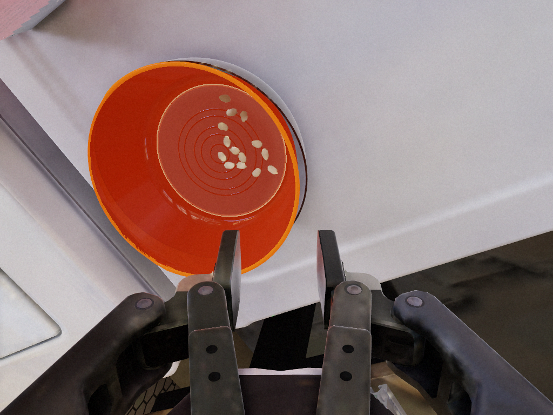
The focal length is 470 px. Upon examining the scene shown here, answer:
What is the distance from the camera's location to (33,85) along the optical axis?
31.2cm

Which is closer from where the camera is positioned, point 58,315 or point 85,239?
point 85,239

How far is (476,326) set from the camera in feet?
5.068

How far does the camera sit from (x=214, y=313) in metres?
0.141

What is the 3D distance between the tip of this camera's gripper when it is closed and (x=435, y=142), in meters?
0.140

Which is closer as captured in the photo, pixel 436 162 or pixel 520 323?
pixel 436 162

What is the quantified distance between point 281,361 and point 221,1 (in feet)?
2.403

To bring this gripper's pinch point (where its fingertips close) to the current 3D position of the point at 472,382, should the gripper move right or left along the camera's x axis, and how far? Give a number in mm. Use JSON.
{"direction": "right", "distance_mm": 49}

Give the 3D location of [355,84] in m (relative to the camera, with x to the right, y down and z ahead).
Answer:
(0.046, -0.071, 0.275)

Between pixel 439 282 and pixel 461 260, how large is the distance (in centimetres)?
10.9

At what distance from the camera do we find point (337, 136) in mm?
294

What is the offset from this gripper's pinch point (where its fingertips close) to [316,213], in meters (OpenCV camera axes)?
(0.027, -0.013, 0.131)

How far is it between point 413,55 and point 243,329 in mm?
1627

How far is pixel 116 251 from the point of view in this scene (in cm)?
44.0

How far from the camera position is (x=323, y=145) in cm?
29.9

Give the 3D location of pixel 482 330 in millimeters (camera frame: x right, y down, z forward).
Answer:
(674, 404, 1550)

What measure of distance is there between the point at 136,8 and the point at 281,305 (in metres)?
0.235

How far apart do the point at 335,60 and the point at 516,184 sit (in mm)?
134

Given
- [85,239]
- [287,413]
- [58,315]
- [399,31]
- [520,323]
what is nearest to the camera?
[287,413]

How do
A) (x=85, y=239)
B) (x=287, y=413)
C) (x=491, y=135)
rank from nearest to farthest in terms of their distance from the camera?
(x=287, y=413) → (x=491, y=135) → (x=85, y=239)

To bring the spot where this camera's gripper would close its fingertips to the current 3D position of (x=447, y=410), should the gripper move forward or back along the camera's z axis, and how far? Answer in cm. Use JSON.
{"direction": "back", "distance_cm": 6.3}

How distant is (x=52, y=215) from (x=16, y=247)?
48 mm

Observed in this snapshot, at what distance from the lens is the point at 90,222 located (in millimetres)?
426

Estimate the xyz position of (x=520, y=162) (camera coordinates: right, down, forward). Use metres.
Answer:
(0.144, -0.027, 0.281)

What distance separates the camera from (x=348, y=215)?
32.4 cm

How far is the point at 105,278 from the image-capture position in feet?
1.371
